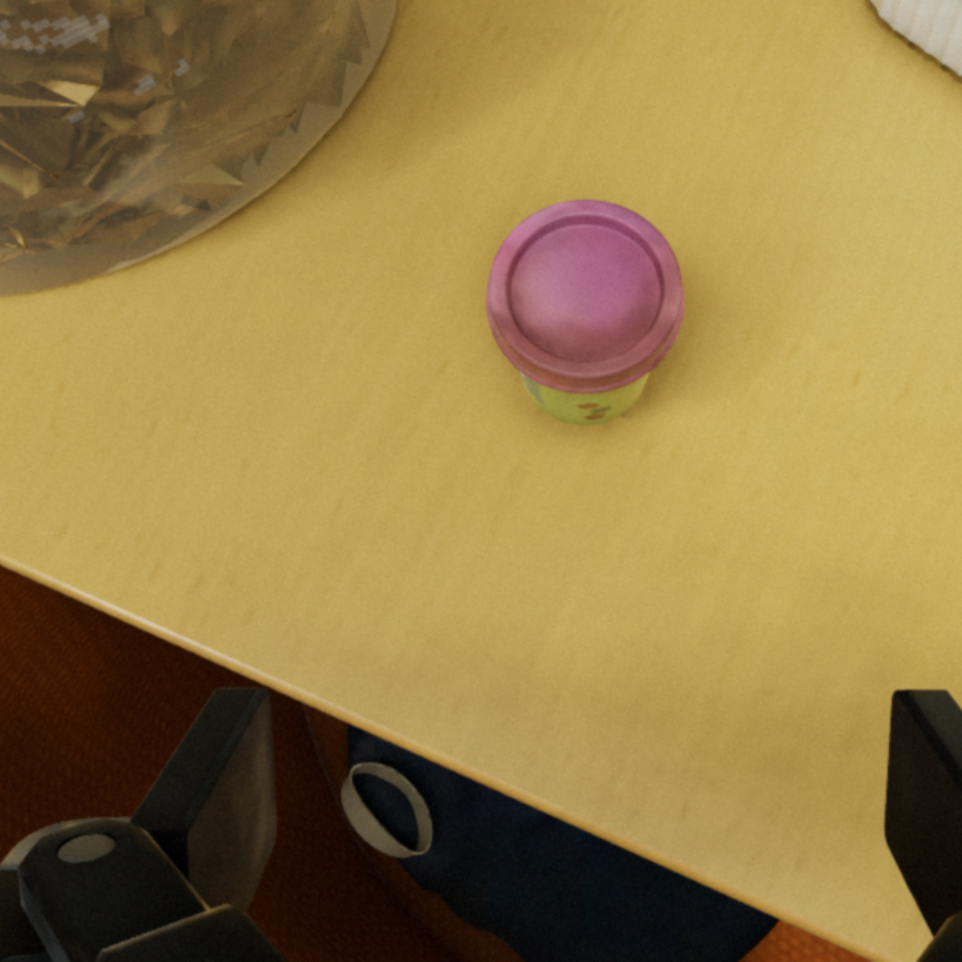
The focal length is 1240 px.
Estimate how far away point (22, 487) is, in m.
0.347
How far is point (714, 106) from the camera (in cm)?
37.7
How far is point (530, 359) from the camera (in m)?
0.293
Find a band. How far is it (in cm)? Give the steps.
Position in the image: (366, 823)
Edges: (349, 773), (426, 850)
Apparent size = √((426 − 349)² + (850 − 773)²) = 109 px
Real size ≈ 4.9 cm
Distance = focal length × real size ÷ apparent size = 1240 × 4.9 ÷ 109 = 55.7 cm
